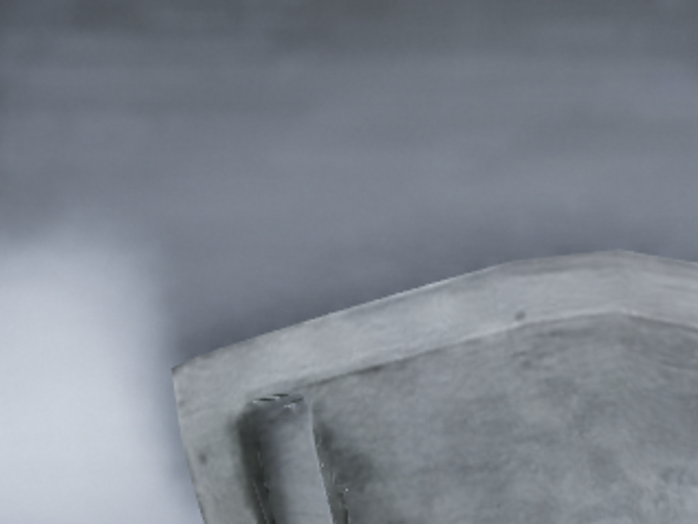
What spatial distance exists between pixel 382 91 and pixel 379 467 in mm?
57

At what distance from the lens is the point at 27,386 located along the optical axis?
141 mm

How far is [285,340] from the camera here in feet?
0.362

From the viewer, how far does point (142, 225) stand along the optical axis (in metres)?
0.142

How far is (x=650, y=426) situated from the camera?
0.317 ft

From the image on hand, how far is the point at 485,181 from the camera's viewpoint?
14.3 cm

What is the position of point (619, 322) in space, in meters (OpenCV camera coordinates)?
(0.025, 0.006, 0.099)

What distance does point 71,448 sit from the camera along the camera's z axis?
141 millimetres

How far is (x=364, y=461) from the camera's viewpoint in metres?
0.104

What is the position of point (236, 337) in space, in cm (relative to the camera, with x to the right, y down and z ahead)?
(-1.3, 0.9, 14.2)

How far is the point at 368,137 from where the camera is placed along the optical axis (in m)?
0.142

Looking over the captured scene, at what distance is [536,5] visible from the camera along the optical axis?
143 millimetres

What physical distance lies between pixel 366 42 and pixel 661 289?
2.39 inches

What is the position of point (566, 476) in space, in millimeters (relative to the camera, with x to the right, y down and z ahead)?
(20, 19, 99)
